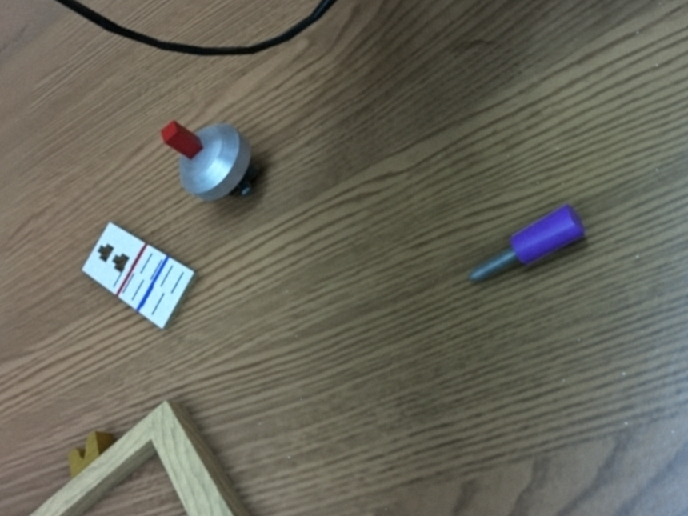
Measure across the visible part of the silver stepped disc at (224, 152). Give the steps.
Physical size ≈ 4.1 cm
Opposite edges: (179, 169), (250, 144)
Size in the image = sqrt((250 - 179)^2 + (169 - 144)^2) = 75 px
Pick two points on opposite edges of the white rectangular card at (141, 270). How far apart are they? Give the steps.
Physical size ≈ 3.6 cm
Opposite edges: (124, 300), (155, 248)
Size in the image = sqrt((155 - 124)^2 + (300 - 248)^2) = 61 px
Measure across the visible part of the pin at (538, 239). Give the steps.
Physical size ≈ 5.1 cm
Opposite edges: (468, 277), (579, 217)
Size in the image = sqrt((579 - 468)^2 + (277 - 217)^2) = 126 px
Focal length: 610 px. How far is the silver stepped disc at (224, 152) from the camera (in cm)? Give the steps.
Depth = focal length * physical size / size in the image = 610 * 4.1 / 75 = 33.3 cm
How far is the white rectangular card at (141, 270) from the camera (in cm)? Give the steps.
Depth = focal length * physical size / size in the image = 610 * 3.6 / 61 = 36.0 cm
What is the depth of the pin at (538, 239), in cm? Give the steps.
Depth = focal length * physical size / size in the image = 610 * 5.1 / 126 = 24.7 cm
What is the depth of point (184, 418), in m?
0.308
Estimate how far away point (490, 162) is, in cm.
28.1
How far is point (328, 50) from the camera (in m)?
0.372
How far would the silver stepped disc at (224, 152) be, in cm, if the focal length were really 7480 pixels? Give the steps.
Depth = focal length * physical size / size in the image = 7480 * 4.1 / 75 = 408.9 cm
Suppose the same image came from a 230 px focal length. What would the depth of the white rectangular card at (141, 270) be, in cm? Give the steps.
Depth = focal length * physical size / size in the image = 230 * 3.6 / 61 = 13.6 cm
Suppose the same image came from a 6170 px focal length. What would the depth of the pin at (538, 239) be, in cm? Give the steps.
Depth = focal length * physical size / size in the image = 6170 * 5.1 / 126 = 249.7 cm
